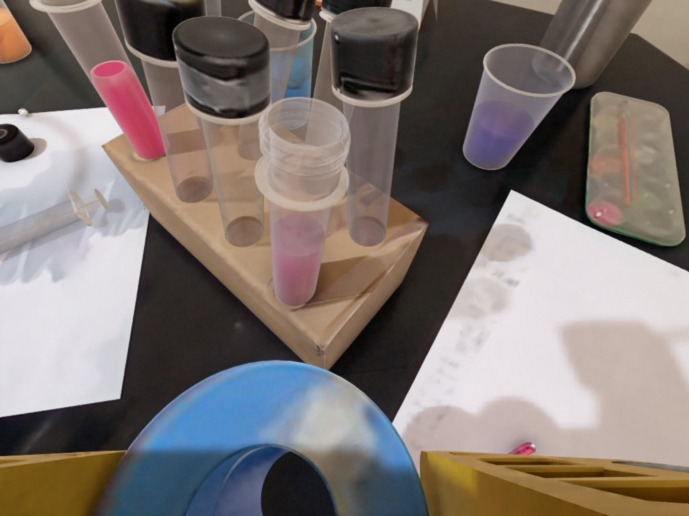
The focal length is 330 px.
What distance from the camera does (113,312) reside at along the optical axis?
0.24 metres

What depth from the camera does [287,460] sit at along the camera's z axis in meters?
0.20

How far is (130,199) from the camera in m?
0.29

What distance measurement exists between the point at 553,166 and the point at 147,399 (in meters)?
0.39

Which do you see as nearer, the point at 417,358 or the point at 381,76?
the point at 381,76

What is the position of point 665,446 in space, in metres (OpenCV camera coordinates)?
(0.197, 0.116, 0.206)

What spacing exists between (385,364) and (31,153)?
1.240ft

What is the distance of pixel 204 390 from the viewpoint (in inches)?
2.47

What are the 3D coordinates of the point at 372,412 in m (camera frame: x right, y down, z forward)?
(0.005, 0.028, 0.061)

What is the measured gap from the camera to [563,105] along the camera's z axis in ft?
1.24

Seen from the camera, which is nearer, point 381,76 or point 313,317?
point 381,76

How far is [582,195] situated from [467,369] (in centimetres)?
20.9

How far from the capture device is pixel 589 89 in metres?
0.39

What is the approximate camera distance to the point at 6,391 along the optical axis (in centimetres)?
21.2

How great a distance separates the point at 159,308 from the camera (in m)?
0.24

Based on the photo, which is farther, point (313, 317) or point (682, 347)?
point (682, 347)

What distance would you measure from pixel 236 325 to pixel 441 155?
248mm
